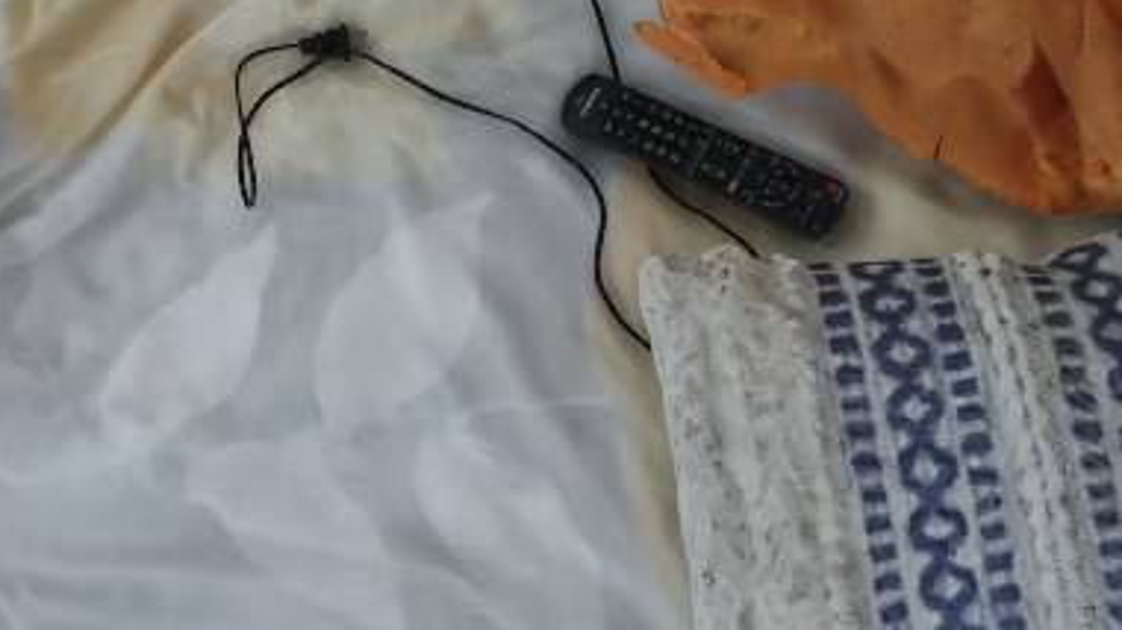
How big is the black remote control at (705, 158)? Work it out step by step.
Real size ≈ 21.4 cm
Opposite edges: (565, 95), (838, 219)
Apparent size = √((838 − 565)² + (219 − 95)²) = 300 px
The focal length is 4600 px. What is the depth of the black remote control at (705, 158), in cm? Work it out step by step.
Depth = focal length × real size / apparent size = 4600 × 21.4 / 300 = 328.1 cm
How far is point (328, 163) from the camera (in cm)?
325.5
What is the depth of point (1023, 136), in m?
3.17
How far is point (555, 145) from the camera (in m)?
3.25
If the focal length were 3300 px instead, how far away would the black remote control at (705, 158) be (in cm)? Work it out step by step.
Depth = focal length × real size / apparent size = 3300 × 21.4 / 300 = 235.4 cm
